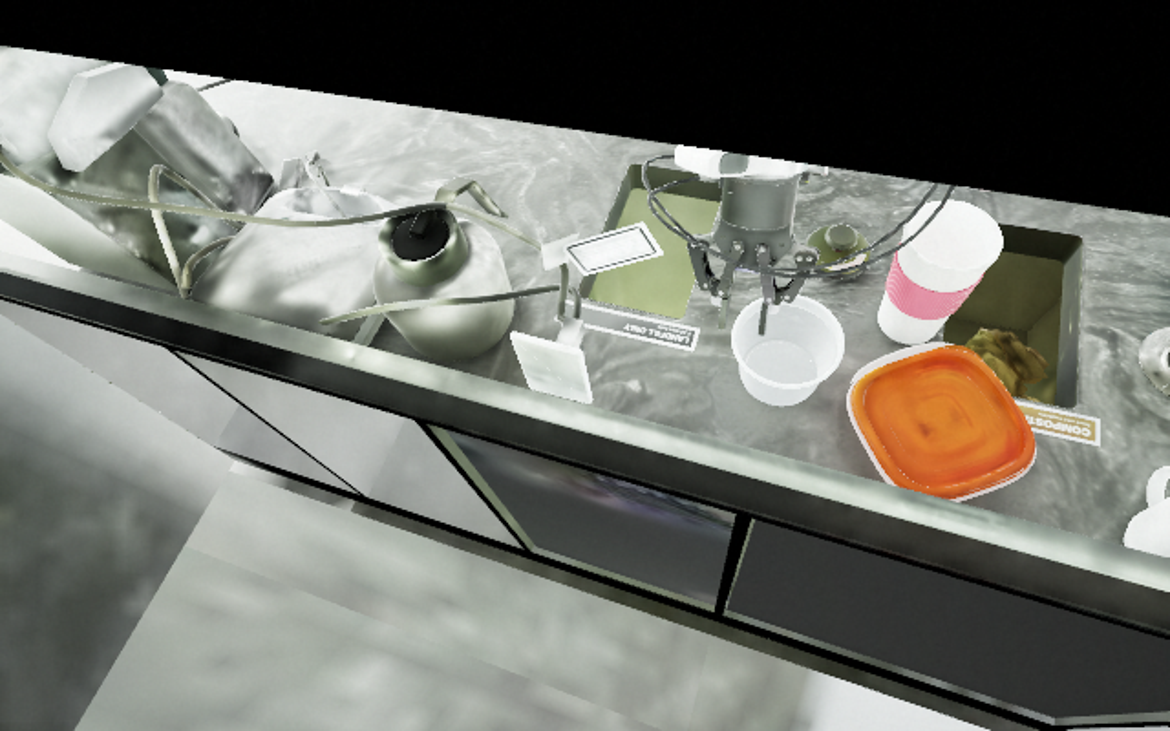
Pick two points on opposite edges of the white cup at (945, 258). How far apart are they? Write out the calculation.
True size ~ 16.9 cm
Opposite edges: (883, 330), (985, 213)
Apparent size = sqrt((985 - 883)**2 + (330 - 213)**2) = 155 px
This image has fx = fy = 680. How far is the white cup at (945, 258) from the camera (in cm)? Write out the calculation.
Depth = focal length * true size / apparent size = 680 * 16.9 / 155 = 74.1 cm
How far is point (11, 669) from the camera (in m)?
1.376
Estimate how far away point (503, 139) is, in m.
1.051
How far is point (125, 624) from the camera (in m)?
1.614
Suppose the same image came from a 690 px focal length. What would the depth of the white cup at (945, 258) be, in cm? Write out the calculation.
Depth = focal length * true size / apparent size = 690 * 16.9 / 155 = 75.2 cm
